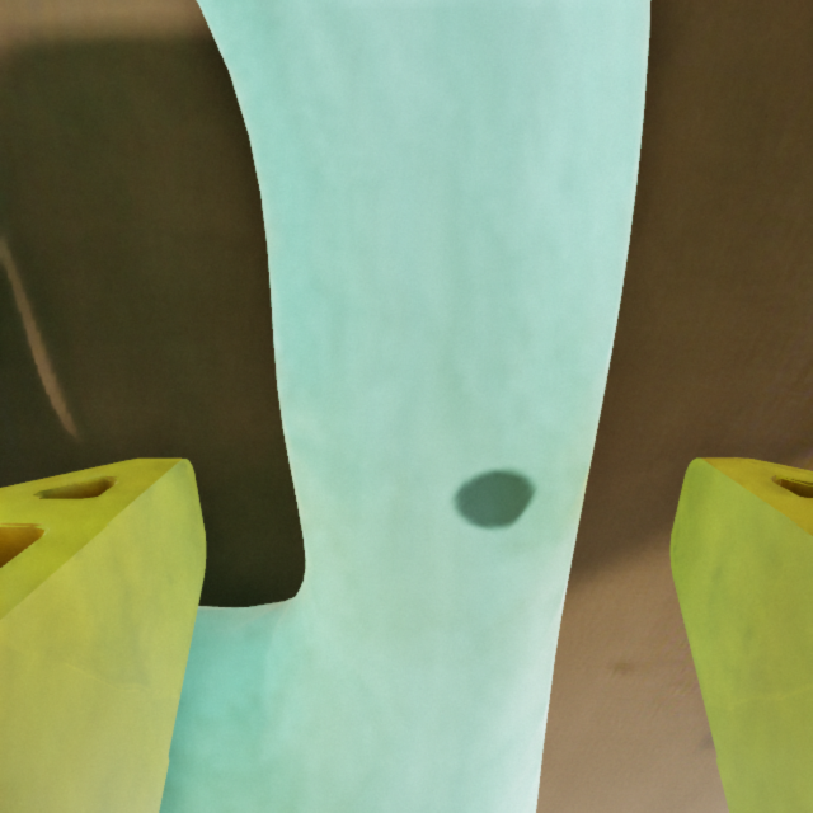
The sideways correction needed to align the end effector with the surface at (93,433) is 2 in to the left.
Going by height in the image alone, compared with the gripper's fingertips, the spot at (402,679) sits lower.
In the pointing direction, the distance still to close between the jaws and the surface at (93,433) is 1 in.
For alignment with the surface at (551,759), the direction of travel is right.
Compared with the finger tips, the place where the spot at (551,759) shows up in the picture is lower.
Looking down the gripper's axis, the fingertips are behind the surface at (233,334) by 1 in.
